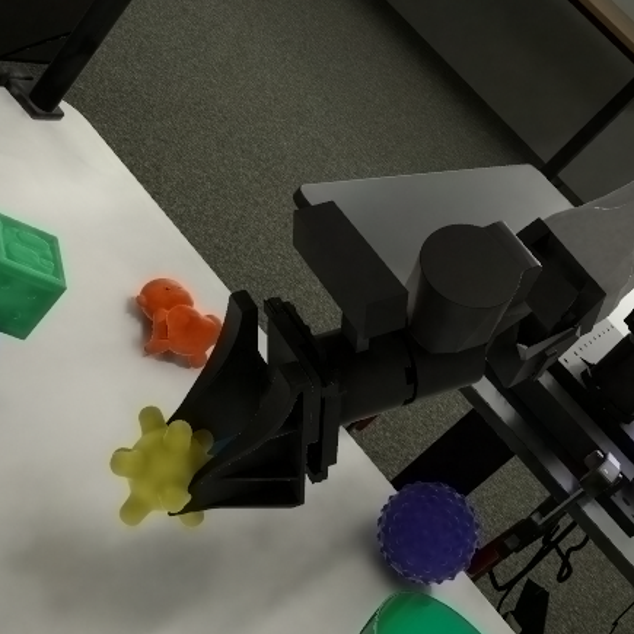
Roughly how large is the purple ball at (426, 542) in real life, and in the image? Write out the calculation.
Actual span ≈ 8.1 cm
Endpoints: (424, 584), (431, 484)
Apparent span = √((431 - 424)² + (584 - 484)²) = 100 px
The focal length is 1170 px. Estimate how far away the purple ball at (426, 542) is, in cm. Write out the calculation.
Depth = focal length × actual span / apparent span = 1170 × 8.1 / 100 = 94.8 cm
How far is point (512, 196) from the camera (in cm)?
168.8
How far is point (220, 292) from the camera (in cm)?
113.7
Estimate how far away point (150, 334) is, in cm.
100.2
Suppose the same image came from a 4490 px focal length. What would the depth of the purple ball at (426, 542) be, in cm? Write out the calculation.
Depth = focal length × actual span / apparent span = 4490 × 8.1 / 100 = 363.7 cm
